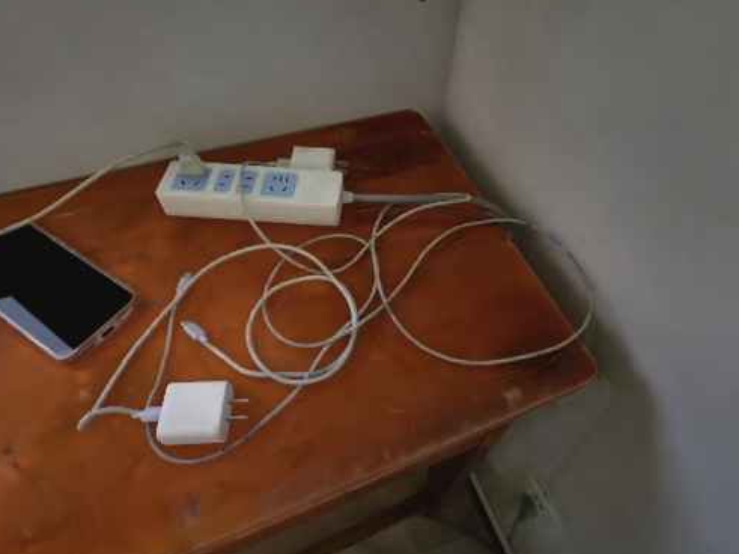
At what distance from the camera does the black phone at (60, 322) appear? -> The depth is 0.402 meters.
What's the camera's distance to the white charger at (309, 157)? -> Estimated at 0.504 meters.
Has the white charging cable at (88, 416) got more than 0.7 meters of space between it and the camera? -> No
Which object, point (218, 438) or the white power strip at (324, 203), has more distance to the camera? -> The white power strip at (324, 203) sits farther back.
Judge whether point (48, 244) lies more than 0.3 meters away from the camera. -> Yes
